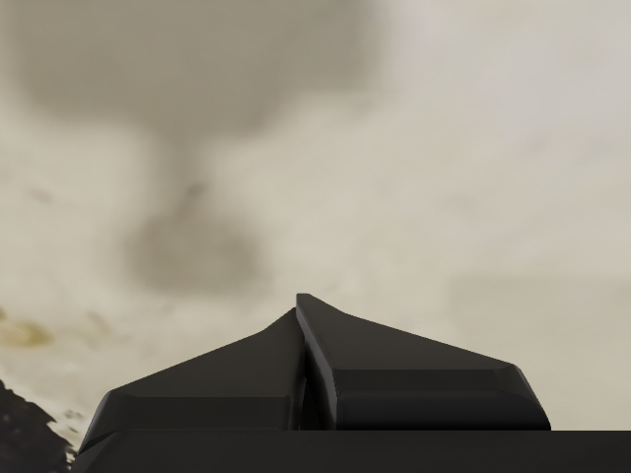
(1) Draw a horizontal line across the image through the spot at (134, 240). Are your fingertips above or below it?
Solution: below
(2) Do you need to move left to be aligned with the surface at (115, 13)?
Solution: yes
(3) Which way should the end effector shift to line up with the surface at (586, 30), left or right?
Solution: right
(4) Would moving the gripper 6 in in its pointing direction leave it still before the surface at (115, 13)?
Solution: no
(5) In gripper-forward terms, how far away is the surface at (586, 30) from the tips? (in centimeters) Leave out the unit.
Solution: 7.1
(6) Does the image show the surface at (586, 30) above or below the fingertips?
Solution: above
